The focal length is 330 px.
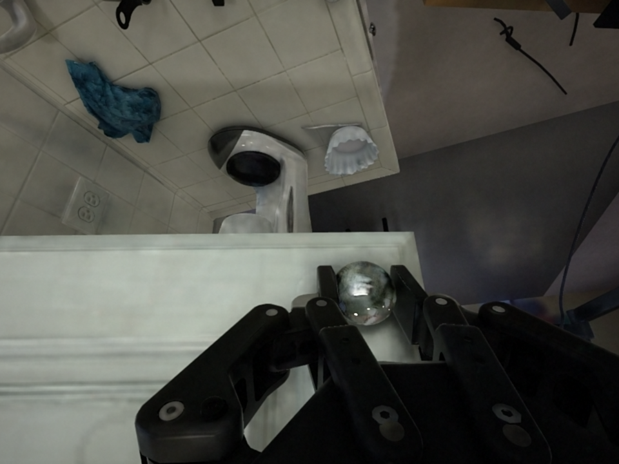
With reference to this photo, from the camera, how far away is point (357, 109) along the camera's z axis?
720 mm

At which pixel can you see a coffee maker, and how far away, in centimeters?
[287,198], 72.6 centimeters

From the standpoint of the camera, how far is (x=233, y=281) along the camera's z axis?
176 mm

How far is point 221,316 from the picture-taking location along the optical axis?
0.550ft

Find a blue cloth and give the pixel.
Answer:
(144,105)

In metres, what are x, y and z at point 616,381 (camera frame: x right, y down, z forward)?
(0.078, 0.038, 0.084)

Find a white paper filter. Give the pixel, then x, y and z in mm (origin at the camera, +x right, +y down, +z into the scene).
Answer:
[353,157], at (109, -187, 834)

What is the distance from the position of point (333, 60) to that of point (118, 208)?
23.03 inches

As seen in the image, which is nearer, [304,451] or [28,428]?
[304,451]

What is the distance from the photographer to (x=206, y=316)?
6.59 inches

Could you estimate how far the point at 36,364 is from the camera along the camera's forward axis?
0.522ft

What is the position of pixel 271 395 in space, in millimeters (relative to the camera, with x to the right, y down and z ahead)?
(-18, 76, 154)

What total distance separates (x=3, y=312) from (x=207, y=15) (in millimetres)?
544

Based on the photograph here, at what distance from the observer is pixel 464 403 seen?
7.7 cm

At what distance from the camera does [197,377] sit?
85mm

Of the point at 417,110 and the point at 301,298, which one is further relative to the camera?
the point at 417,110

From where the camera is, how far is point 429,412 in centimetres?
7.8

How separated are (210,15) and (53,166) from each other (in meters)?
0.431

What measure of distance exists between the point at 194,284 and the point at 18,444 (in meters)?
0.096

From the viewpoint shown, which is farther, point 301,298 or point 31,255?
point 31,255
